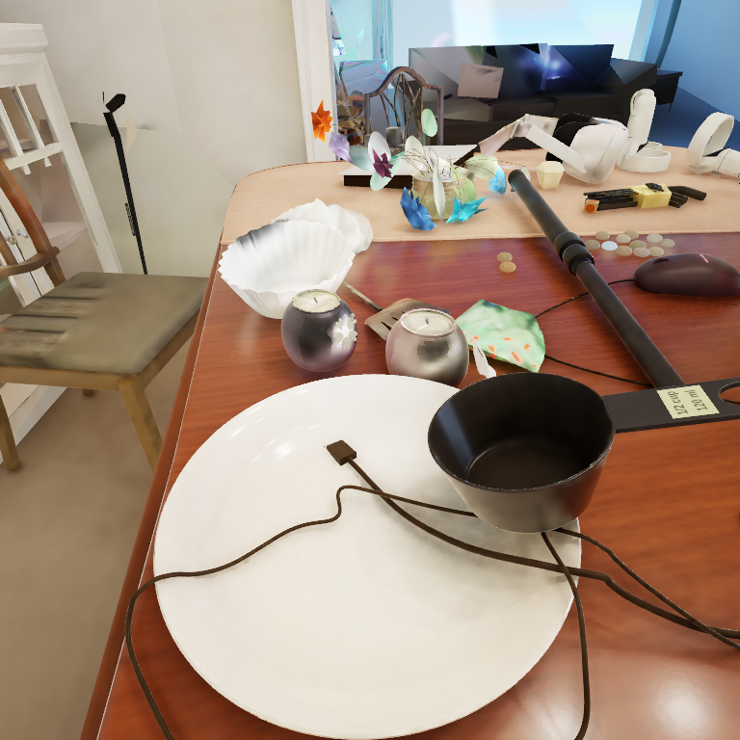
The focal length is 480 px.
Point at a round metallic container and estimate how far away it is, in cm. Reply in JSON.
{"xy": [429, 335], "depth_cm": 34.0}
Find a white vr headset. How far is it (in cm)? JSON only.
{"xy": [598, 139], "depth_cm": 81.1}
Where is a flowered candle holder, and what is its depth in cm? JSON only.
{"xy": [319, 338], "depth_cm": 37.9}
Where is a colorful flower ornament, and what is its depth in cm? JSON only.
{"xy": [446, 197], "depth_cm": 70.9}
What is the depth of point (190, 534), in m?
0.253
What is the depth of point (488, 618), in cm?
22.5
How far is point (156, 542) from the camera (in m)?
0.238
